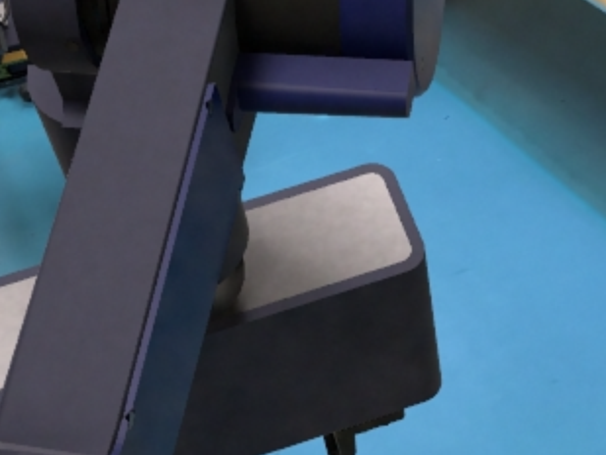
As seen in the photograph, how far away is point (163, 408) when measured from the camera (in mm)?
311

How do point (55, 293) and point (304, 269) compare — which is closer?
point (55, 293)

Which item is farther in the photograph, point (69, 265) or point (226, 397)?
point (226, 397)

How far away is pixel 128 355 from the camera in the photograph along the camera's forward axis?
11.67 inches

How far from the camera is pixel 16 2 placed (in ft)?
1.179

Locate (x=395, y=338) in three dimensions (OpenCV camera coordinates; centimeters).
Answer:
(3.1, 3.7, 50.4)

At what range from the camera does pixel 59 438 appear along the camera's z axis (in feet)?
0.951

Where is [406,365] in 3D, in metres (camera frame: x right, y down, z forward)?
(0.036, 0.047, 0.520)

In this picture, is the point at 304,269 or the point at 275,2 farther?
the point at 304,269

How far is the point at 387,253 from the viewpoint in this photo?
18.97 inches

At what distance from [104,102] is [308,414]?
0.222 m

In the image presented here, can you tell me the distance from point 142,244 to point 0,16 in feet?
2.171

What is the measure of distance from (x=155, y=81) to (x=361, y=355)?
19.9 centimetres

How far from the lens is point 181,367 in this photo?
32.1cm

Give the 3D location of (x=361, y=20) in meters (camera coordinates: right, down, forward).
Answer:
(0.013, -0.047, 0.339)

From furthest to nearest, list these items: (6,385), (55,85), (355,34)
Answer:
(55,85) → (355,34) → (6,385)

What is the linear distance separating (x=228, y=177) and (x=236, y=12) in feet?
0.124

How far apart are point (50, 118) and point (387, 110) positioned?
4.06 inches

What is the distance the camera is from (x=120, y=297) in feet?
0.996

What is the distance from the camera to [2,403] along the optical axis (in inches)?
11.63

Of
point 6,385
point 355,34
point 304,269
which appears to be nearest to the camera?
point 6,385

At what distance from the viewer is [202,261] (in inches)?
13.00

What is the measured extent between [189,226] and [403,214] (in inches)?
7.12
